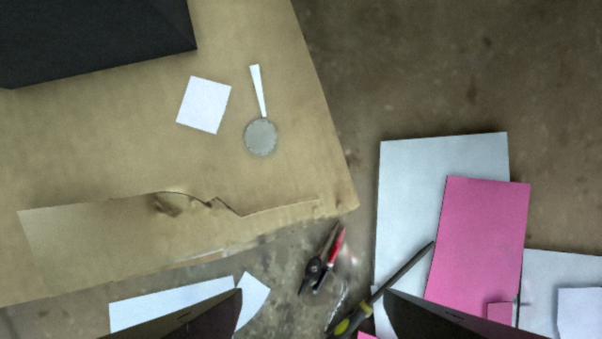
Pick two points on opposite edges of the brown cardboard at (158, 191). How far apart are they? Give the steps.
True size ≈ 15.4 cm
Edges: (118, 67), (183, 267)
Size in pixels = √((183 - 118)² + (267 - 67)²) = 210 px
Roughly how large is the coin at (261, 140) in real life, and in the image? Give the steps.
True size ≈ 2.7 cm
Edges: (261, 118), (261, 155)
Size in pixels = 155 - 118 = 37 px
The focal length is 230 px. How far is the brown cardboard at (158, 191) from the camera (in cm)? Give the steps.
Depth = focal length · true size / size in pixels = 230 · 15.4 / 210 = 16.9 cm
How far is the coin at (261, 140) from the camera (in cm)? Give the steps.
Depth = focal length · true size / size in pixels = 230 · 2.7 / 37 = 16.8 cm
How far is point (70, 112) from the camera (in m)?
0.17
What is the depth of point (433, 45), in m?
0.20
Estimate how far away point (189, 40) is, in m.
0.15
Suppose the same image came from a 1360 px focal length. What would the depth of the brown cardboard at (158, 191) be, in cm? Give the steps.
Depth = focal length · true size / size in pixels = 1360 · 15.4 / 210 = 99.7 cm
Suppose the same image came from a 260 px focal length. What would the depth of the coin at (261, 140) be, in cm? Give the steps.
Depth = focal length · true size / size in pixels = 260 · 2.7 / 37 = 19.0 cm
